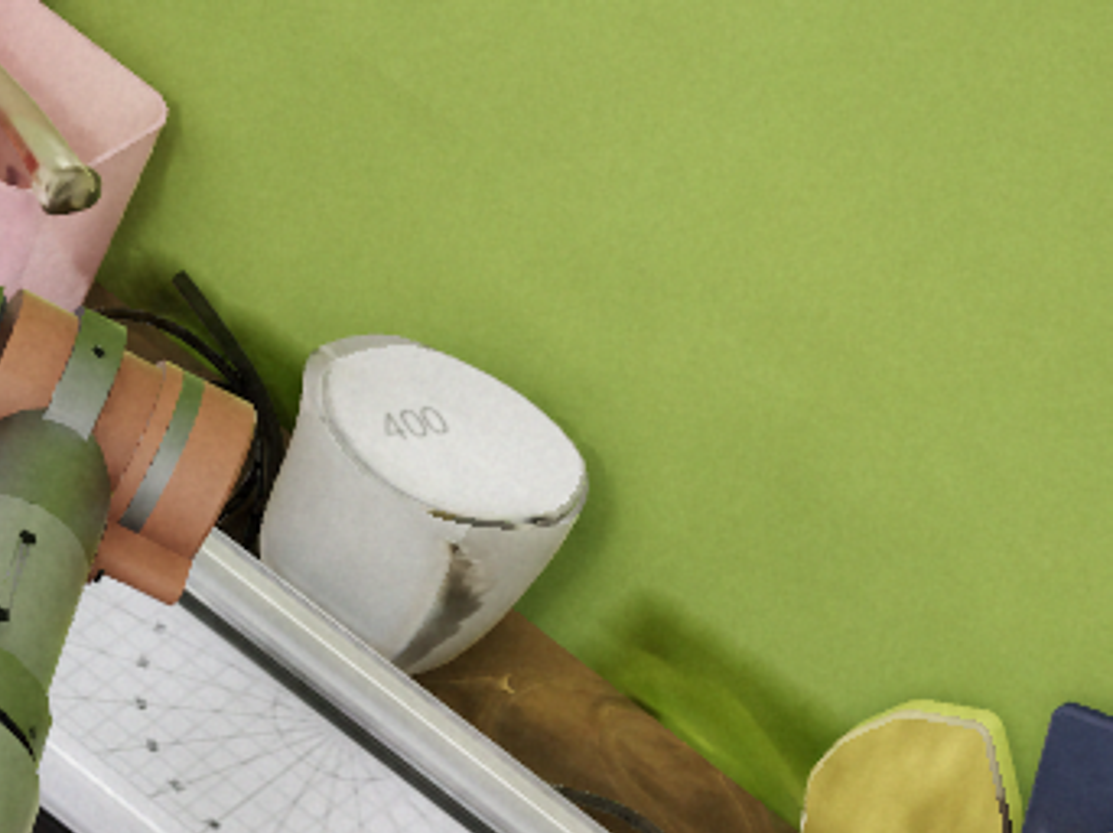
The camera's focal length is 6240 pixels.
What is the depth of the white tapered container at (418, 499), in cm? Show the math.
Actual span: about 9.6 cm
Opposite edges: (299, 407), (528, 585)
Span in the image = sqrt((528 - 299)^2 + (585 - 407)^2) = 290 px
Distance from the camera = focal length * actual span / span in the image = 6240 * 9.6 / 290 = 206.6 cm
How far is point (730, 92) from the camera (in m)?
1.948
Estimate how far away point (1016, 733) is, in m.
1.993
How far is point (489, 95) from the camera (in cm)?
201.6
